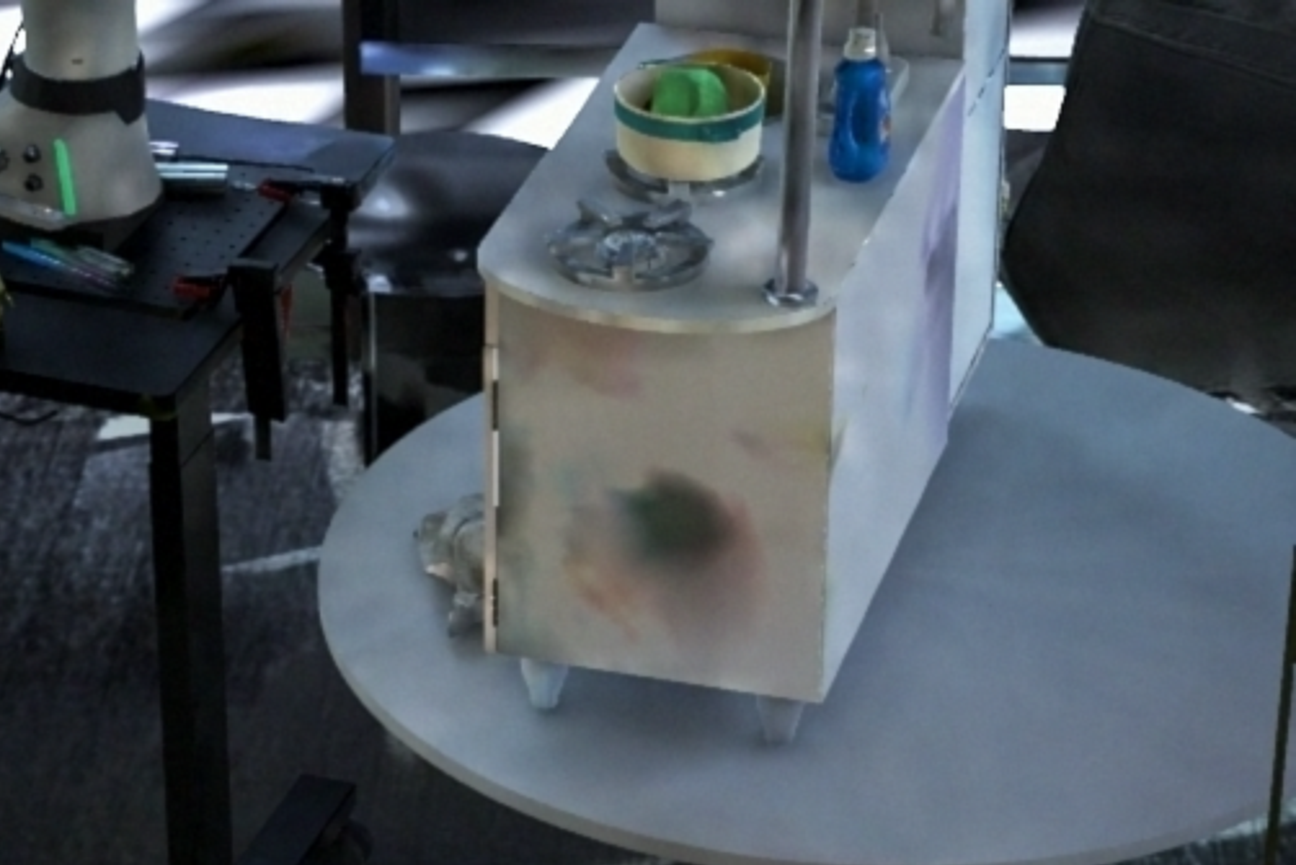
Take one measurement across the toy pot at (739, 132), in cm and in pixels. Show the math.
Physical size ≈ 11.9 cm
Edge pixels: (617, 120), (761, 120)
Apparent size = 761 − 617 = 144 px
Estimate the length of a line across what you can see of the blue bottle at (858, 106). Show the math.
Physical size ≈ 10.4 cm
Edge pixels: (858, 61), (858, 183)
Apparent size = 183 − 61 = 122 px
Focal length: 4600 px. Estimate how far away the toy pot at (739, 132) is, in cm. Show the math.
Distance from the camera = focal length × physical size ÷ apparent size = 4600 × 11.9 ÷ 144 = 380.1 cm
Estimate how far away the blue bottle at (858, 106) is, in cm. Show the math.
Distance from the camera = focal length × physical size ÷ apparent size = 4600 × 10.4 ÷ 122 = 392.1 cm
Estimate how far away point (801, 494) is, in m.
3.786
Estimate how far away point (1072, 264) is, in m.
5.283
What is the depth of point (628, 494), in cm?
383.6
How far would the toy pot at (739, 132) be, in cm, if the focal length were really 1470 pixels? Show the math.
Distance from the camera = focal length × physical size ÷ apparent size = 1470 × 11.9 ÷ 144 = 121.5 cm
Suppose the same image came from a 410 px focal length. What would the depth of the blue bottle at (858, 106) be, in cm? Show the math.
Distance from the camera = focal length × physical size ÷ apparent size = 410 × 10.4 ÷ 122 = 35.0 cm
